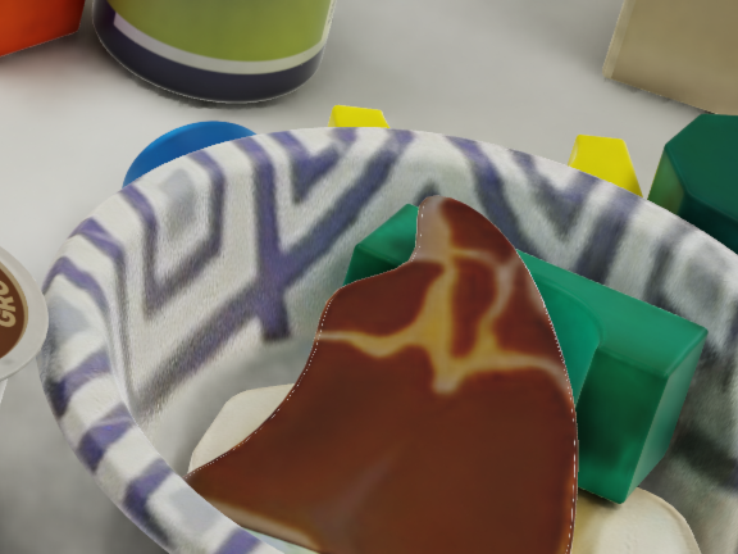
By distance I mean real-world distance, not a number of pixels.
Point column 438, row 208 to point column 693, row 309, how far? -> Approximately 5.6 centimetres.
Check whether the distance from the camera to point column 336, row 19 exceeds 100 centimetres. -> No
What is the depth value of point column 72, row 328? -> It's roughly 59.9 centimetres from the lens.
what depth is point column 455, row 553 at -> Point column 455, row 553 sits about 59.4 centimetres away.
